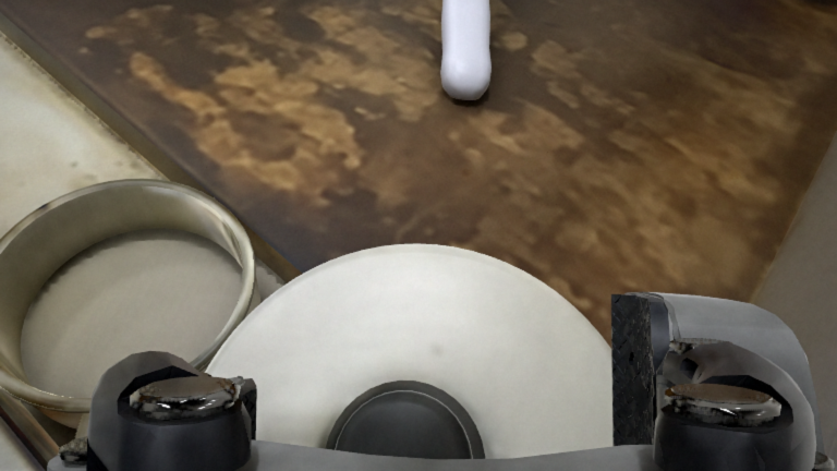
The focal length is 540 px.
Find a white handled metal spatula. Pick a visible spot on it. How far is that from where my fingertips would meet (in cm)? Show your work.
Where the fingertips would meet: at (431, 410), depth: about 12.5 cm
White handled metal spatula: at (470, 25), depth: about 31.6 cm
Ahead = object depth - fingertip depth = 31.6 - 12.5 = 19.1 cm
Right of the fingertips: about 2.7 cm
Down from the fingertips: about -16.2 cm
Distance = sqrt(ahead^2 + right^2 + down^2) = sqrt(19.1^2 + 2.7^2 + (-16.2)^2) = 25.2 cm
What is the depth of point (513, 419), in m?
0.17
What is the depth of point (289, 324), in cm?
17.7
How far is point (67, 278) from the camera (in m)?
0.25
